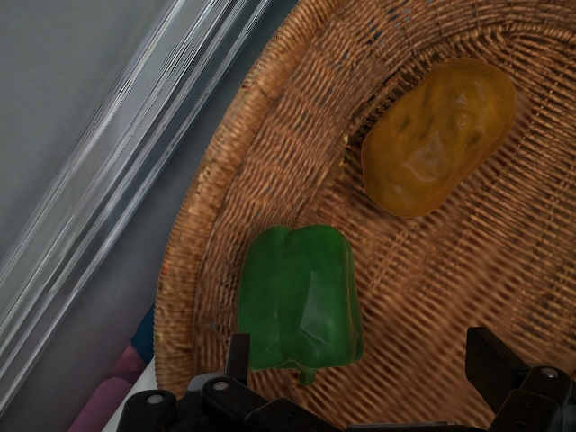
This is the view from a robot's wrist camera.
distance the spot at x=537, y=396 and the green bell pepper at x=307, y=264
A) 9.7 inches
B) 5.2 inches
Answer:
B) 5.2 inches
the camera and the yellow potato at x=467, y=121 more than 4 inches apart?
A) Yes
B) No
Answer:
A) Yes
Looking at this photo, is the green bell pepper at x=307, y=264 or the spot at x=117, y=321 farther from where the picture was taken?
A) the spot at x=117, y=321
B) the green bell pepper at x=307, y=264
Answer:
A) the spot at x=117, y=321
